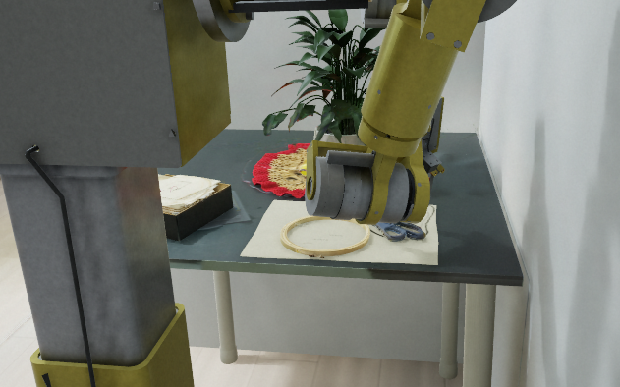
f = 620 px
- For the plant seen at (348,111) and pixel (503,4), which is farther from the camera? Reply in plain English.
- Looks like the plant seen at (348,111).
- How far into the scene is the wooden embroidery hoop seen at (284,242), counting from the camera? Reply in plain English.
- I'd estimate 41.3 inches.
- Looking at this photo, what's the depth of pixel (234,12)? Reply in plain English.
- Estimated at 22.1 inches.
- What's the z-distance of pixel (41,170) from the camera? Reply in plain English.
- Its depth is about 23.8 inches.
- Straight-line distance, the plant seen at (348,111) to the wooden embroidery hoop seen at (284,242)? Reply in plain English.
- The distance is about 15.9 inches.
- Distance of pixel (308,248) from the lens? Reply in plain English.
- 40.2 inches.
- Need depth of pixel (353,238) from the camera. Reply in plain English.
- Somewhere near 42.2 inches.
- What is the depth value of pixel (315,251)? Reply in plain English.
- Estimated at 39.8 inches.
